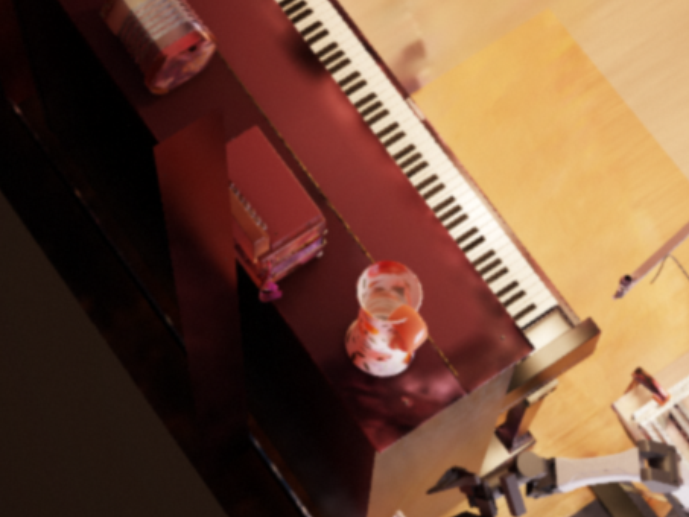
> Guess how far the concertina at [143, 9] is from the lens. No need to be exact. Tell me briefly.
It's roughly 4.4 meters from the lens.
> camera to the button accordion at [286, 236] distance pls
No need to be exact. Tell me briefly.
Close to 4.2 meters.
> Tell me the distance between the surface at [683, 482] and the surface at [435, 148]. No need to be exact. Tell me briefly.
Straight line: 1.1 meters.
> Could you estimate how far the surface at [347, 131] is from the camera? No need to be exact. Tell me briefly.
4.5 meters from the camera.
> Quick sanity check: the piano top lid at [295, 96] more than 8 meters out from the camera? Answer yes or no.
No.
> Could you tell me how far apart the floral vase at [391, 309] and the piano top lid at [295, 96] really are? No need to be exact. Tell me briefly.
Roughly 0.6 meters in a straight line.
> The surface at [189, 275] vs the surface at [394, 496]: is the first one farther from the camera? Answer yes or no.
No.
